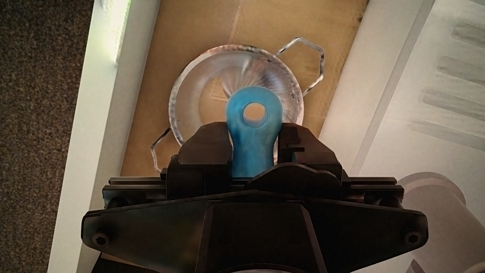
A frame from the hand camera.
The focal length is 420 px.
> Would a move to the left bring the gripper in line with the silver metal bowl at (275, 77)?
nope
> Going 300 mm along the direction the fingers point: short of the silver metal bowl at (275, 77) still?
nope
